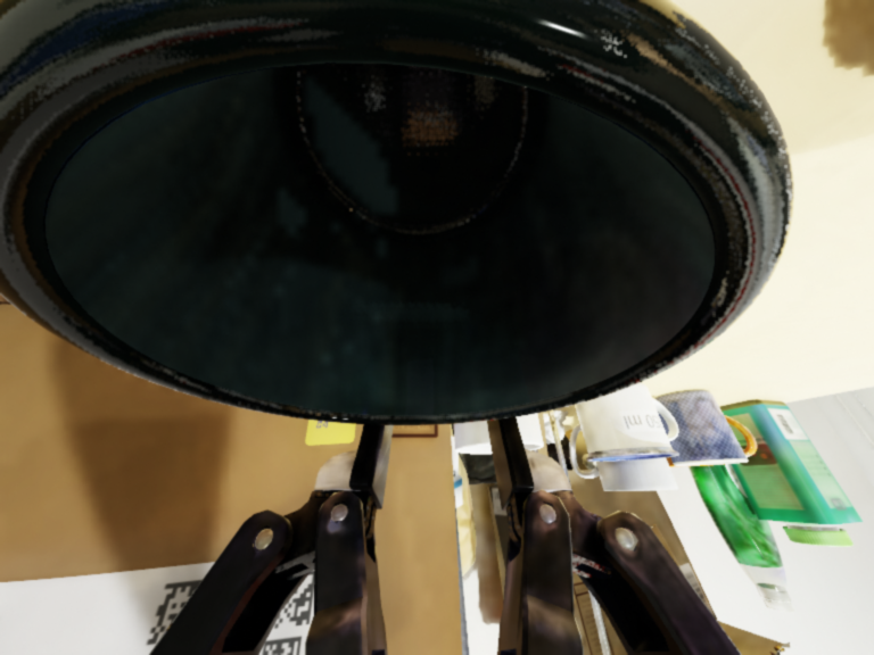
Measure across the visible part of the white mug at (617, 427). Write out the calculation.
True size ≈ 12.7 cm
Endpoints: (582, 435), (672, 416)
Size in pixels = √((672 - 582)² + (435 - 416)²) = 92 px
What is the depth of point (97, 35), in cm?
1.3
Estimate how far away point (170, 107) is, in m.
0.030
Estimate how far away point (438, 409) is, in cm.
9.6
